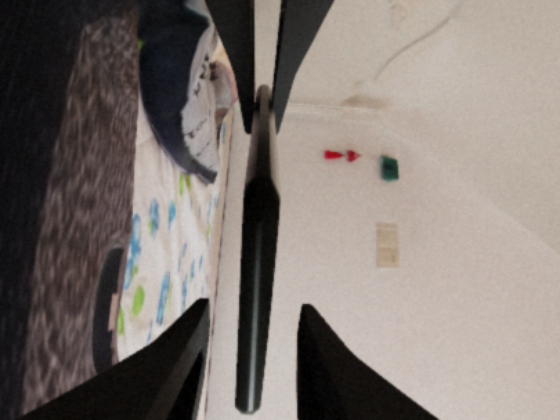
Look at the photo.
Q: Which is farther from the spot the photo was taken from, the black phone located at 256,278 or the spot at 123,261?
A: the spot at 123,261
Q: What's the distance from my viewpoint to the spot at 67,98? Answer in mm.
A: around 242 mm
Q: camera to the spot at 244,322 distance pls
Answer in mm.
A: around 106 mm
